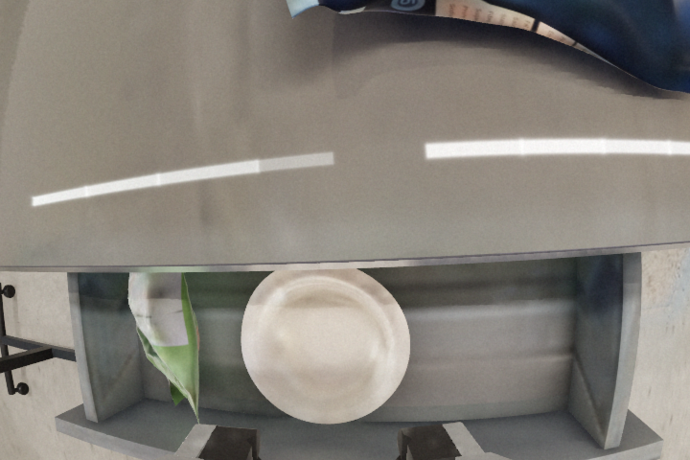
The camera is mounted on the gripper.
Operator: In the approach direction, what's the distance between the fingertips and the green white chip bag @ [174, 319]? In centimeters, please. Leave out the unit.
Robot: 23.9
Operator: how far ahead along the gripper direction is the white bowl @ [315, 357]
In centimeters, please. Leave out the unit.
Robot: 28.9
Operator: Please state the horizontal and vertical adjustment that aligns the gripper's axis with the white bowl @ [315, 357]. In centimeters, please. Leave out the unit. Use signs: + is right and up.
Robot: [-0.9, -7.1]
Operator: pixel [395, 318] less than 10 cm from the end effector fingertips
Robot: No
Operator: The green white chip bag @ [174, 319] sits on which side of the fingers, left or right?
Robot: left
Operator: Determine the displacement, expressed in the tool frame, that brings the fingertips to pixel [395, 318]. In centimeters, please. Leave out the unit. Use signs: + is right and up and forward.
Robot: [5.8, -1.9, 23.3]
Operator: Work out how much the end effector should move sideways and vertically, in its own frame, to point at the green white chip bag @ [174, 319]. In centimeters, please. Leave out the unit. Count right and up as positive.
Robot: [-13.3, -2.5]
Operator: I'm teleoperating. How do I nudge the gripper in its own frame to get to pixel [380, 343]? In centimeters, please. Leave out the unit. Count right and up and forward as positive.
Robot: [5.1, -4.9, 26.1]
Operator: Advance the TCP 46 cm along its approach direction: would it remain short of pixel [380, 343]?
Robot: No
